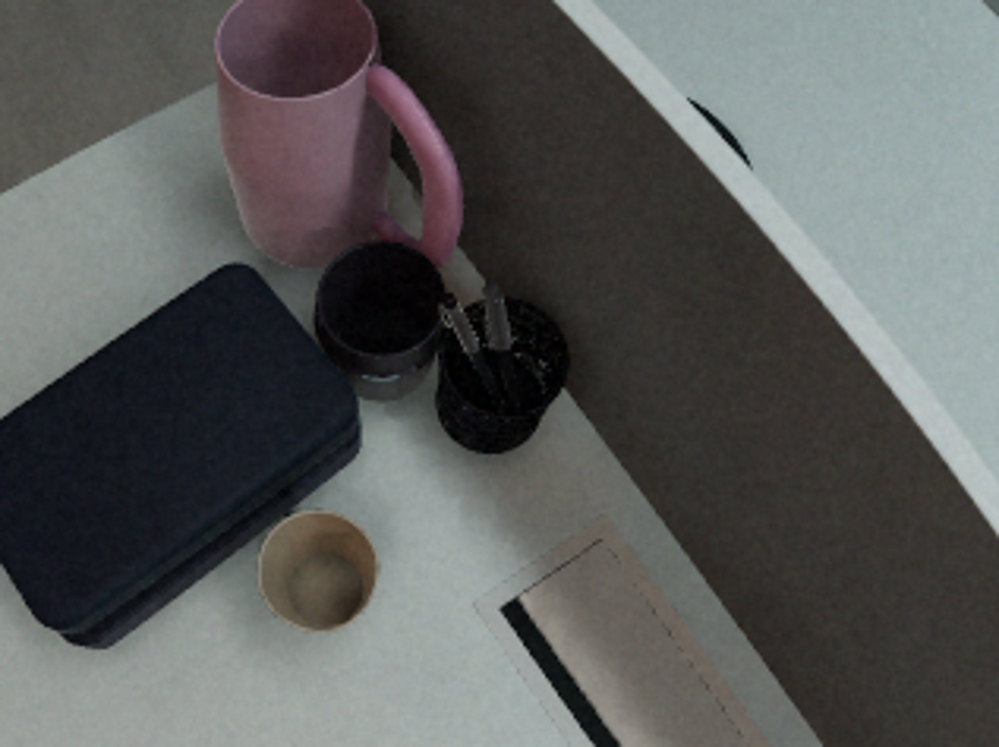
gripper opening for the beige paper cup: 7.9 cm.
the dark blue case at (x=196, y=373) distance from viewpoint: 61.1 cm.
